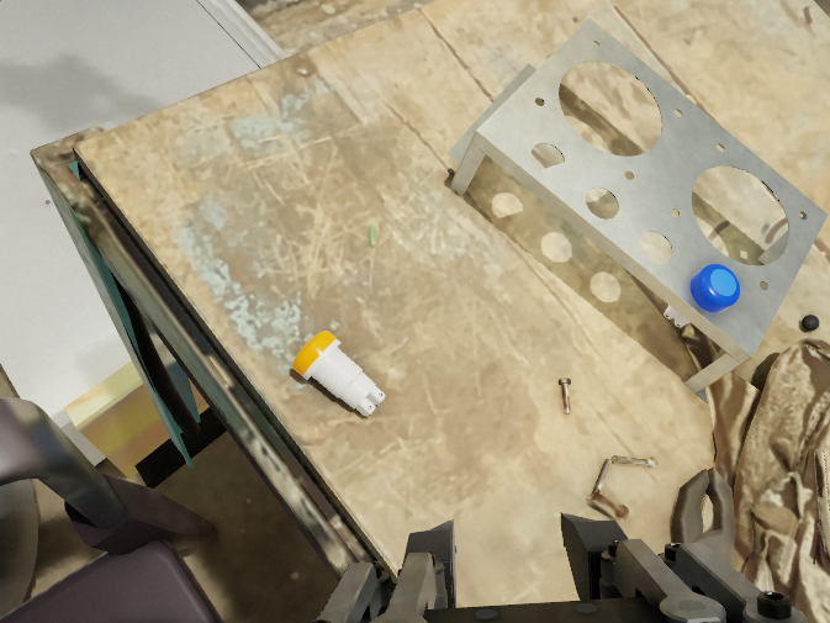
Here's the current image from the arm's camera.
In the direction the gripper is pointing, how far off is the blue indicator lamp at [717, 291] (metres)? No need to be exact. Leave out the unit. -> 0.15
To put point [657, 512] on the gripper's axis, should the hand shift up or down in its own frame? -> down
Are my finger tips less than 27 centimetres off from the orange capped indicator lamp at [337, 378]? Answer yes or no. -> Yes
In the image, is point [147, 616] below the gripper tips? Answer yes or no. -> Yes
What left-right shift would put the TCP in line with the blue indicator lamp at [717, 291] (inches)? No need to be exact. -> 5 right
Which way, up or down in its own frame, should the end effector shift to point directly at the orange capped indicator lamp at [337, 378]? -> up
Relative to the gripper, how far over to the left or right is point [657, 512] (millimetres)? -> 103 right
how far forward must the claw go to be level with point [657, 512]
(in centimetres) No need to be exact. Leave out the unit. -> 17
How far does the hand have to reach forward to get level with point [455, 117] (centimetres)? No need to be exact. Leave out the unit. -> 24
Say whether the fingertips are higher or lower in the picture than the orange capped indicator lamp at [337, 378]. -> Lower
